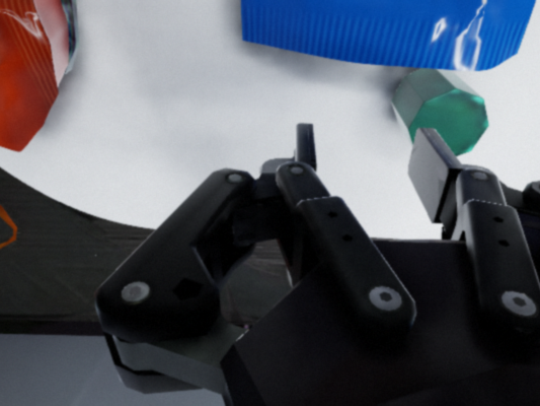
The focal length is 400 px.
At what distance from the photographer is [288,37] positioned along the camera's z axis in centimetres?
18.7

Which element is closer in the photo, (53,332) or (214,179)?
(214,179)

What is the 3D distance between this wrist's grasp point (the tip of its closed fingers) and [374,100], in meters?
0.080

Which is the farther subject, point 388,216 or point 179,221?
point 388,216

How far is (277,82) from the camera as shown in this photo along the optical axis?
0.754ft

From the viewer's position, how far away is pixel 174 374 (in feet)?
0.273

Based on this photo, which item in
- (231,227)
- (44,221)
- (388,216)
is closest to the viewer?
(231,227)

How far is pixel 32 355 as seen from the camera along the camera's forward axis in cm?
140.6

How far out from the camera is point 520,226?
93 mm

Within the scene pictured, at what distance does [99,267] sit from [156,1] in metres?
1.291

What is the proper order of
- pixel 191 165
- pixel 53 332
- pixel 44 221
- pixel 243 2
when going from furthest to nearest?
pixel 53 332 > pixel 44 221 > pixel 191 165 > pixel 243 2

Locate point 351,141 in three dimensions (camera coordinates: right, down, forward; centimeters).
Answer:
(5.1, -3.8, 25.0)

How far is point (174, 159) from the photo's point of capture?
0.856ft

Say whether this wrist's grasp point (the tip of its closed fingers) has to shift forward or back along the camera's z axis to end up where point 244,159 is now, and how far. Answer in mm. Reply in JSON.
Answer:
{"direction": "forward", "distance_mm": 93}

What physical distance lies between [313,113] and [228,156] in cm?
6.1

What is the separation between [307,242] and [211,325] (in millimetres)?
32

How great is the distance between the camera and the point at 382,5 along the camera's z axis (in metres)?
0.168

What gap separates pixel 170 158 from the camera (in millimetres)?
261

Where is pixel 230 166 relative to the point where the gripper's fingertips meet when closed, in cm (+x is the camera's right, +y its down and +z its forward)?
(-6.3, 0.1, 9.6)

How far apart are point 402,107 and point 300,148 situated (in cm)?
10.3

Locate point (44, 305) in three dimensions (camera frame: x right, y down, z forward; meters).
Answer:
(-0.802, 0.362, 1.468)

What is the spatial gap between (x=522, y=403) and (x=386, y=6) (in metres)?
0.166

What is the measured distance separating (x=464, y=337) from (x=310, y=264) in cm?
4.3

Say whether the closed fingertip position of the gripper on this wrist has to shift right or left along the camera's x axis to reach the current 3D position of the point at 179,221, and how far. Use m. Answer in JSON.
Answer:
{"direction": "left", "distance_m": 0.060}

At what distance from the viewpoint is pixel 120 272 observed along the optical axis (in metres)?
0.085

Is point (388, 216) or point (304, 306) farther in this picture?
point (388, 216)

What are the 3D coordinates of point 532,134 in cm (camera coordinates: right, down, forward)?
(16.3, -4.3, 24.4)
